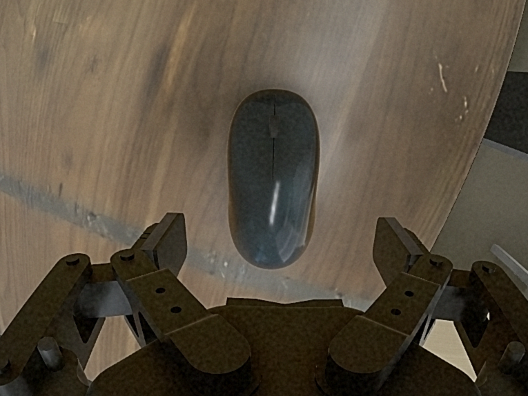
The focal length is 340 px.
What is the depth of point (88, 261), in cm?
9.4
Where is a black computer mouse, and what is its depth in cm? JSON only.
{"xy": [266, 165], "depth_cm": 18.9}
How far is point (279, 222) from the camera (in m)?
0.19
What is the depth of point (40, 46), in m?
0.19
